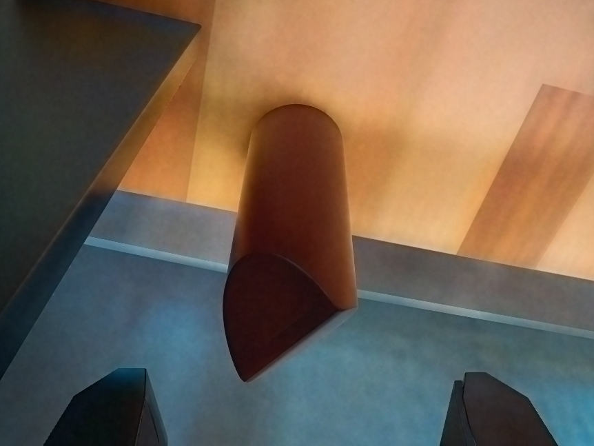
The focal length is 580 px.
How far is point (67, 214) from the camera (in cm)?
7.7
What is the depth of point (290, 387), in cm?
21.4
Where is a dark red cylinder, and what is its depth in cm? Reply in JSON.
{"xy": [304, 216], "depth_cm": 11.8}
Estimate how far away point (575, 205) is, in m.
0.183
